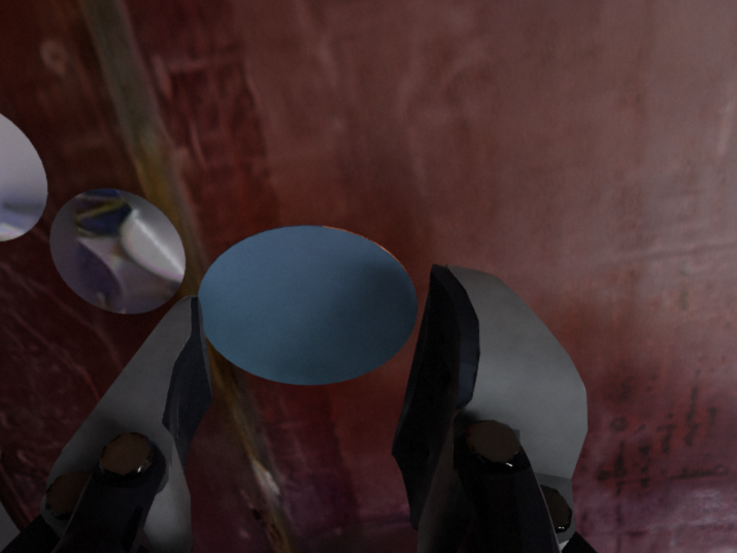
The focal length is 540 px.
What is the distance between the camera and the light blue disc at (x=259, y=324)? That's 12.9 cm.
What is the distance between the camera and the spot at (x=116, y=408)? That's 9.3 cm.
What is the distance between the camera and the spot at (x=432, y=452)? That's 11.2 cm.
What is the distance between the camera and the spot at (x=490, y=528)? That's 7.0 cm.
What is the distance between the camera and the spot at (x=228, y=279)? That's 12.0 cm.
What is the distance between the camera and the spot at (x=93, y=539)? That's 6.4 cm.
